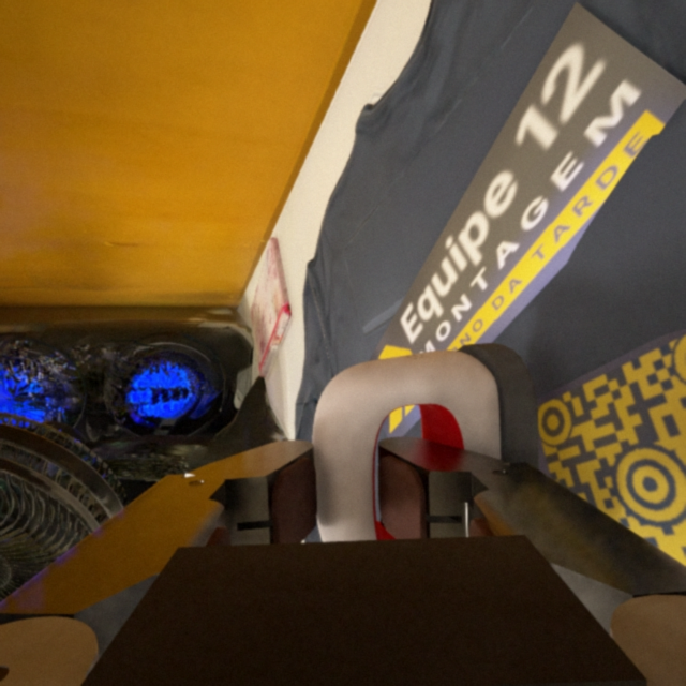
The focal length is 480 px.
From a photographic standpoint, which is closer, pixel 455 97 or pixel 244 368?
pixel 455 97

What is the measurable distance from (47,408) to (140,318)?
9.30 inches

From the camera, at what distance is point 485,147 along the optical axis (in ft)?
0.91

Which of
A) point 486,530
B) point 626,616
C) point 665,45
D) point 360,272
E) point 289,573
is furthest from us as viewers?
point 360,272

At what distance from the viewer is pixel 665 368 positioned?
0.595 ft

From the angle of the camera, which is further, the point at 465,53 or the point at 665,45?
the point at 465,53

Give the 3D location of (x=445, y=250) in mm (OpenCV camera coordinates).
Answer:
(67, -61, 312)

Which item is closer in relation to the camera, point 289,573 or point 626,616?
point 289,573

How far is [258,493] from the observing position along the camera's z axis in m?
0.16

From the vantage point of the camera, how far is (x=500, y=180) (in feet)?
0.85

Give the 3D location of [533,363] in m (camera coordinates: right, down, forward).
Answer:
(0.099, 0.011, 0.248)

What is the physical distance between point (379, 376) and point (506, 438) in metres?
0.05

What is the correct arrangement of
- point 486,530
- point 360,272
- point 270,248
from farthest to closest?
point 270,248, point 360,272, point 486,530

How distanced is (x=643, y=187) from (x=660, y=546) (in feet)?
0.46

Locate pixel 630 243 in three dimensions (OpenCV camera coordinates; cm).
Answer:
(11.7, -4.0, 19.3)

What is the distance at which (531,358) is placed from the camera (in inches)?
9.80

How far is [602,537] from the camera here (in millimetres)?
106

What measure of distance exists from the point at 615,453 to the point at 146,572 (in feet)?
0.61

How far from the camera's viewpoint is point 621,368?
19.9 centimetres

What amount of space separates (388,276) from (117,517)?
30.7cm

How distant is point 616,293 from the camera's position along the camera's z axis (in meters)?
0.20

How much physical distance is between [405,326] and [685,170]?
21.4 cm

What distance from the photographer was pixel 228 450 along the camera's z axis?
84.5 cm
